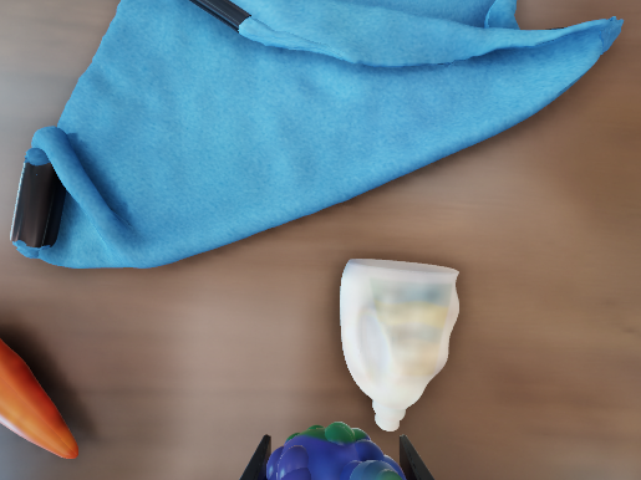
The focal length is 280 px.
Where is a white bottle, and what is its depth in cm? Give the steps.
Location: (380, 330)
Endpoints: (390, 431), (402, 261)
Size in pixels = sqrt((402 - 390)**2 + (431 - 261)**2) = 170 px
Real size ~ 9.7 cm
Distance = focal length * real size / size in pixels = 280 * 9.7 / 170 = 16.0 cm
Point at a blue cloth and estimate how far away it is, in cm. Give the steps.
Location: (214, 64)
Endpoints: (72, 93), (563, 93)
Size in pixels = 563 - 72 = 491 px
Real size ~ 25.4 cm
Distance = focal length * real size / size in pixels = 280 * 25.4 / 491 = 14.5 cm
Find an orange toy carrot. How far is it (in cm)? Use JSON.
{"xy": [34, 415], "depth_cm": 16.6}
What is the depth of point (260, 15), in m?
0.139
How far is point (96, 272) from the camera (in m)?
0.173
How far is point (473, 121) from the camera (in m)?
0.149
